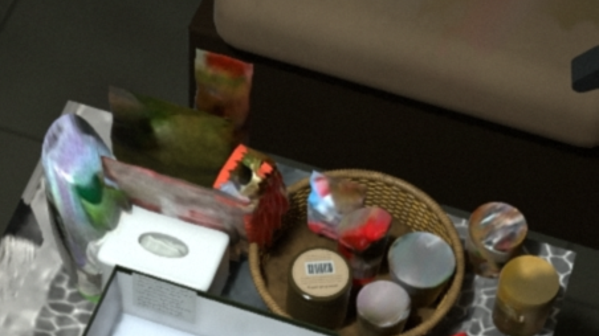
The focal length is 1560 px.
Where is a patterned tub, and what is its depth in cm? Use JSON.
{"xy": [496, 236], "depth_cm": 228.3}
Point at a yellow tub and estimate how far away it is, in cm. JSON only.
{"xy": [510, 312], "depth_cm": 223.7}
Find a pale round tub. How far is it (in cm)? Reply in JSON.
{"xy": [419, 269], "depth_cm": 223.9}
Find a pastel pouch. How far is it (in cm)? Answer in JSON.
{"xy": [74, 201], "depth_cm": 226.2}
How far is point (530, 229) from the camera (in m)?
2.91
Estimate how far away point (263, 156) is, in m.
2.17
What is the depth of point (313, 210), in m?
2.31
